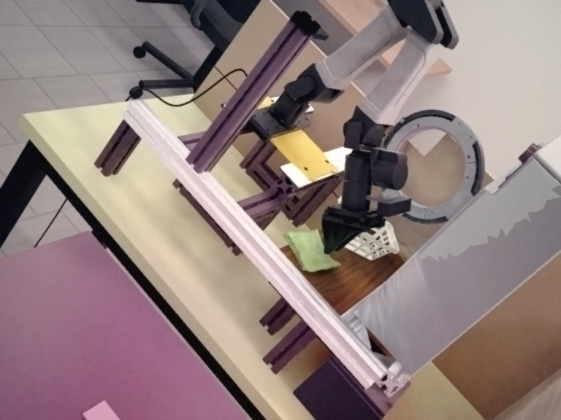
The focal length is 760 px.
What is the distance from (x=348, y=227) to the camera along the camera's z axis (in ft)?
4.852

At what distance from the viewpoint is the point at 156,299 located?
1.472 meters

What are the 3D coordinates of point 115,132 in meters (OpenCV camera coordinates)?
(-0.322, -0.152, 1.475)

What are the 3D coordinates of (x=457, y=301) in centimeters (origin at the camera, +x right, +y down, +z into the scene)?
(30.2, 15.6, 128.6)

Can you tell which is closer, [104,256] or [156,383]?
[156,383]

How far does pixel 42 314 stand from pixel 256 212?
44.4 centimetres

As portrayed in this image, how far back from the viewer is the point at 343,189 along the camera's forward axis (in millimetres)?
1475

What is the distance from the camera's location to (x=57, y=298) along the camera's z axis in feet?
3.983

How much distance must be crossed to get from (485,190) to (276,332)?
1.668ft

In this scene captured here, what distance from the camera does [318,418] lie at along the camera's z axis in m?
1.380

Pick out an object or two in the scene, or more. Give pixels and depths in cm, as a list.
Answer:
- green towel (305, 250): 149.8 cm
- white basket (357, 242): 167.2 cm
- laundry machine (510, 216): 121.3 cm

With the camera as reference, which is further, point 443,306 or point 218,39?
point 218,39

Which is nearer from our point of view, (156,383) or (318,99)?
(156,383)

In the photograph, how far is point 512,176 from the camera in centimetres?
120.1

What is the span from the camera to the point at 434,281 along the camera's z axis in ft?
4.264

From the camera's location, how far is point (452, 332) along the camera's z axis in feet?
4.273

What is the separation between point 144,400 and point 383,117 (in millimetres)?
664

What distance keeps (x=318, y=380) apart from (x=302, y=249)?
0.881 ft
